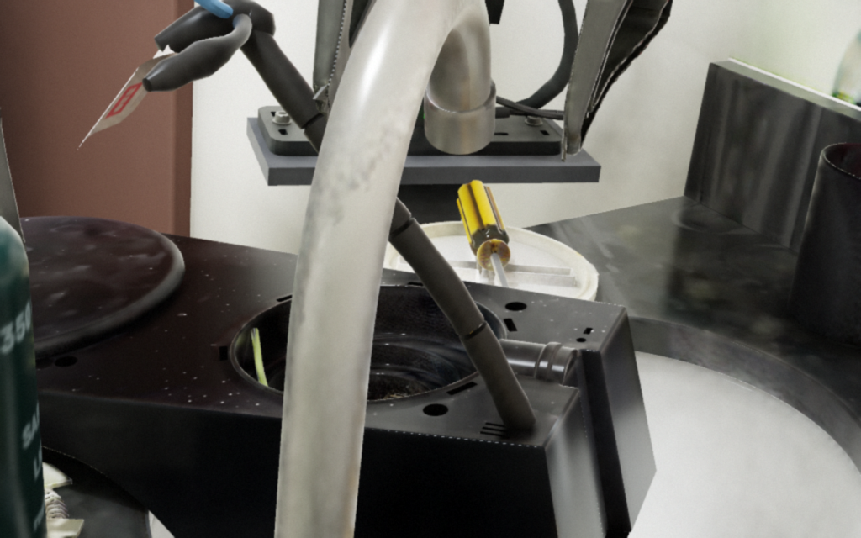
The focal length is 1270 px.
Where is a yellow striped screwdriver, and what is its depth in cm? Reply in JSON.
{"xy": [473, 203], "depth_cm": 70.2}
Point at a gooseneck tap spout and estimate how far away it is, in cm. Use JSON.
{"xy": [441, 37], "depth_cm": 27.3}
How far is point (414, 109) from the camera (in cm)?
26.0
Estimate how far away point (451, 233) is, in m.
0.72
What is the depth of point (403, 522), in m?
0.44
